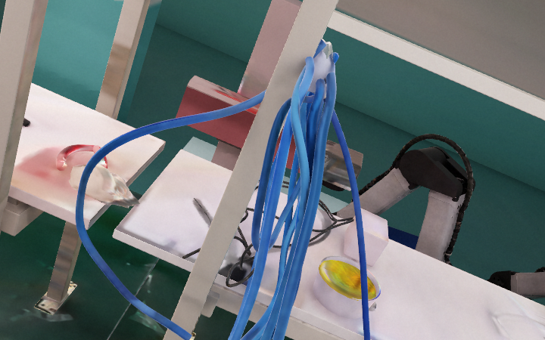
Of the spot at pixel (356, 214) and the spot at pixel (414, 140), the one in front from the camera's view is the spot at pixel (356, 214).
Of the spot at pixel (333, 310) and the spot at pixel (432, 136), the one in front from the camera's view is the spot at pixel (333, 310).
Of the spot at pixel (419, 167) and the spot at pixel (327, 185), the one in front from the camera's view is the spot at pixel (419, 167).
Relative to the camera, the spot at pixel (123, 201) sits at a depth of 77.1 cm.
In the real scene, the spot at pixel (432, 136) and the spot at pixel (356, 214) are separated by 46.5 cm, point to point.
